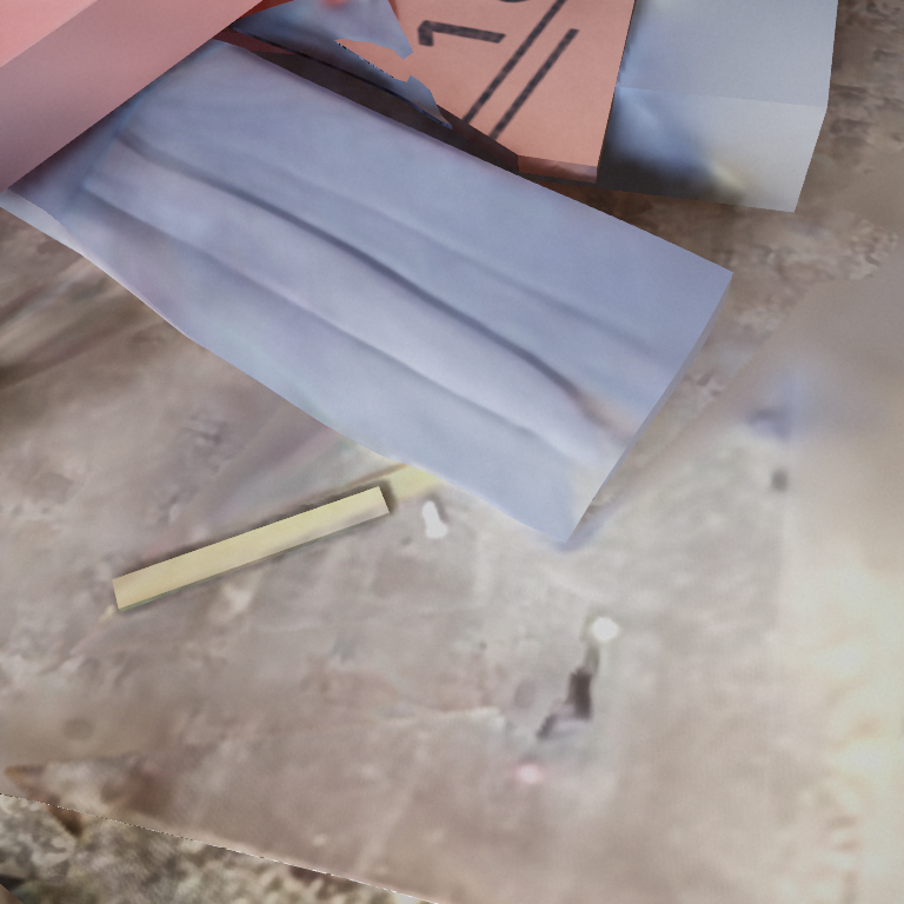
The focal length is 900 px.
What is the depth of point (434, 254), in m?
0.619
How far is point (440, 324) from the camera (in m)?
0.608
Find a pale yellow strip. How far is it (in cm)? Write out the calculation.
Position in the image: (333, 523)
Endpoints: (115, 596), (384, 500)
Size in the image = sqrt((384 - 115)^2 + (596 - 500)^2) = 286 px
Physical size: about 18.3 cm
Distance from the camera = focal length * physical size / size in the image = 900 * 18.3 / 286 = 57.6 cm
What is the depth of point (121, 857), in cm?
50.8
